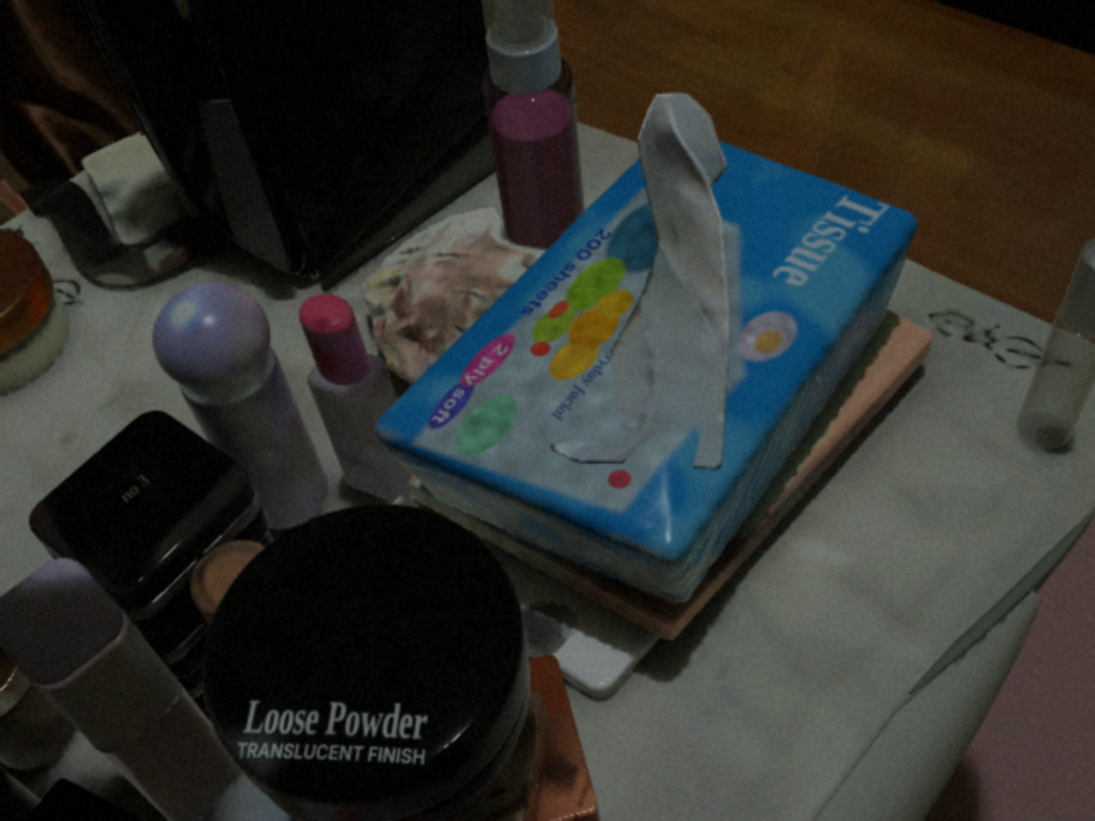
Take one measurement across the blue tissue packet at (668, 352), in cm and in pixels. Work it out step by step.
Real span ~ 11.6 cm
Edge pixels: (535, 260), (798, 442)
Span in the image = sqrt((798 - 535)**2 + (442 - 260)**2) = 320 px
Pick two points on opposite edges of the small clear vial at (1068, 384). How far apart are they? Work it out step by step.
Real span ~ 2.0 cm
Edge pixels: (1035, 372), (1089, 392)
Span in the image = sqrt((1089 - 1035)**2 + (392 - 372)**2) = 58 px
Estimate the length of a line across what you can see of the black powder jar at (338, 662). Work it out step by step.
Real span ~ 7.4 cm
Edge pixels: (201, 662), (528, 662)
Span in the image = 528 - 201 = 327 px
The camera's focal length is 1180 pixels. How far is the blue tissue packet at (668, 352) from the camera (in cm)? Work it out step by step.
Depth = focal length * real span / span in the image = 1180 * 11.6 / 320 = 42.8 cm
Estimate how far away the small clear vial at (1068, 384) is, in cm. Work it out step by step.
Depth = focal length * real span / span in the image = 1180 * 2.0 / 58 = 40.7 cm
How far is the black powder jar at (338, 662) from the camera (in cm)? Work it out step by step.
Depth = focal length * real span / span in the image = 1180 * 7.4 / 327 = 26.7 cm
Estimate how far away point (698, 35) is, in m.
1.315
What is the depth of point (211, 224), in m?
0.560
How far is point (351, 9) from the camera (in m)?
0.476
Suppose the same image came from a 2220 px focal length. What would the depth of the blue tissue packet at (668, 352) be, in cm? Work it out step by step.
Depth = focal length * real span / span in the image = 2220 * 11.6 / 320 = 80.5 cm
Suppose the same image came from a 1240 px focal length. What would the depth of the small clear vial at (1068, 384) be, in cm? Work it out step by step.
Depth = focal length * real span / span in the image = 1240 * 2.0 / 58 = 42.8 cm
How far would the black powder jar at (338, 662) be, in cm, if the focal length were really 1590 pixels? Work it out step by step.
Depth = focal length * real span / span in the image = 1590 * 7.4 / 327 = 36.0 cm
